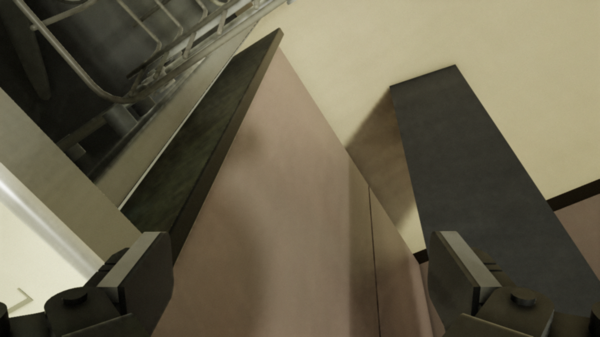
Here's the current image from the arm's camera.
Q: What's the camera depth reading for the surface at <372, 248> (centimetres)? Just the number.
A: 85.2
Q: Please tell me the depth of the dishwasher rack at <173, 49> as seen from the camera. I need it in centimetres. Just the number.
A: 42.6
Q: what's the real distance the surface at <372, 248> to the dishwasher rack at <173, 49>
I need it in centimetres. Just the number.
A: 55.3
